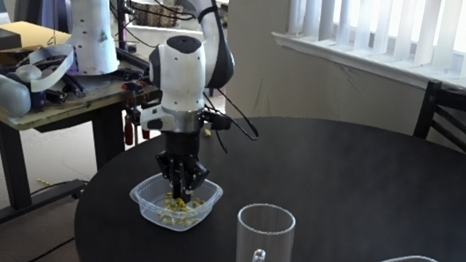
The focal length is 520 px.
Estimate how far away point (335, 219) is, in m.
1.100
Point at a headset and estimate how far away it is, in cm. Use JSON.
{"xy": [24, 86], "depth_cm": 137.0}
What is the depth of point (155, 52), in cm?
107.8
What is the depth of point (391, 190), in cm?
121.2
